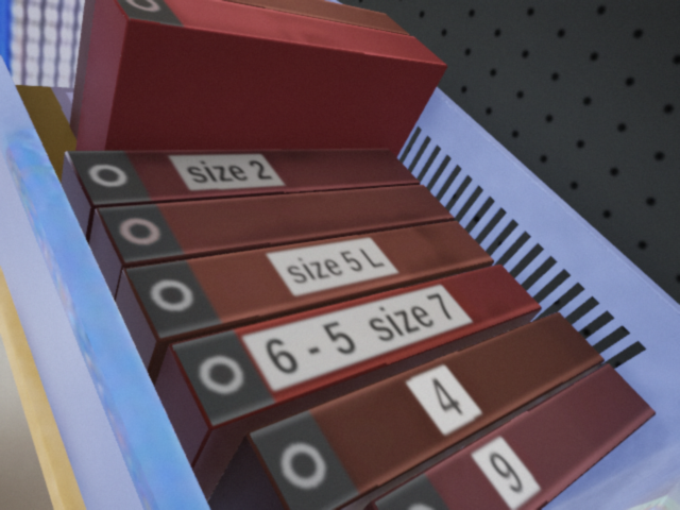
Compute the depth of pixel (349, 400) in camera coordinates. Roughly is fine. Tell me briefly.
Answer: The depth is 0.18 meters.
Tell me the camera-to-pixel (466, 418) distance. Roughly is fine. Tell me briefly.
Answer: It's 0.19 meters away.
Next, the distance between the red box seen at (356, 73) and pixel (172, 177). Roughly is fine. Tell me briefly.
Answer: I'd say 0.10 meters.
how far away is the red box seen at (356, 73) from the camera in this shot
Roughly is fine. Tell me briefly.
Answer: About 0.26 meters from the camera.
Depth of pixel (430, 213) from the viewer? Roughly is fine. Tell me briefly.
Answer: The depth is 0.28 meters.
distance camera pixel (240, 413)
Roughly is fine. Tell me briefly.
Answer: About 0.16 meters.
